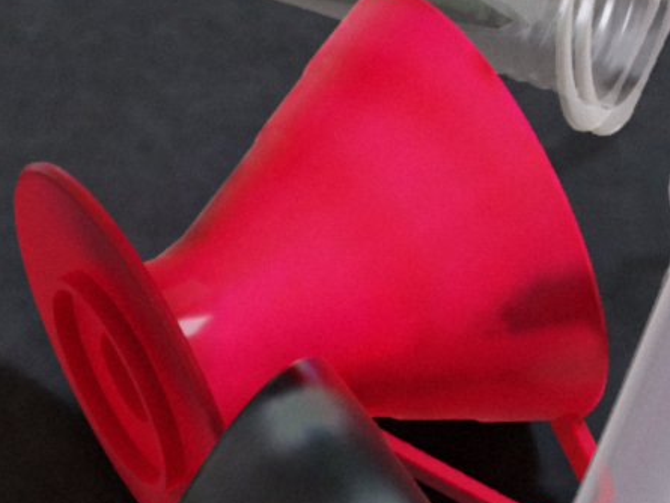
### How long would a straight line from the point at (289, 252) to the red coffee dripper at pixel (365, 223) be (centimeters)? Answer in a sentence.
The distance is about 1.5 cm.

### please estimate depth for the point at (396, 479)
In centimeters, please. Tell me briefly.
Depth: 74.2 cm.

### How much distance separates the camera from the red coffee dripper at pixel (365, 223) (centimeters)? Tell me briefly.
76.9 cm from the camera.

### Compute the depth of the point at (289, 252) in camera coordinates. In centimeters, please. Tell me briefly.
77.2 cm from the camera.

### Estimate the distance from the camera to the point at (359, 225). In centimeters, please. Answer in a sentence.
It's 77.0 cm away.

